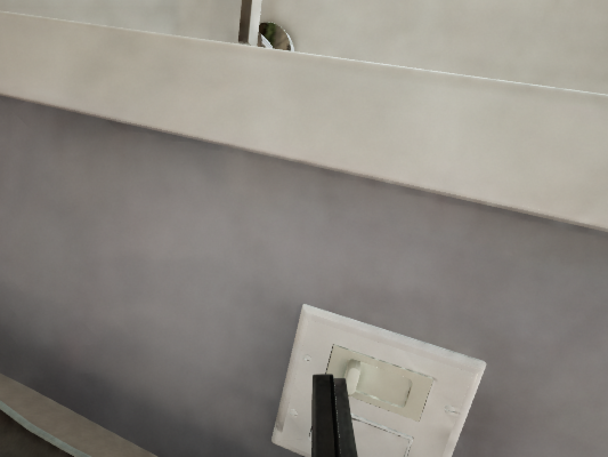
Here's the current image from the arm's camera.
quick check: the dimmer slider at pixel column 351, row 373 or the spot at pixel column 455, row 189 closer to cam?
the spot at pixel column 455, row 189
For this image, is the spot at pixel column 404, row 194 less than 74 mm away from the camera? Yes or no?
no
Estimate how far from the lens the spot at pixel column 43, row 66 is.
roughly 191 mm
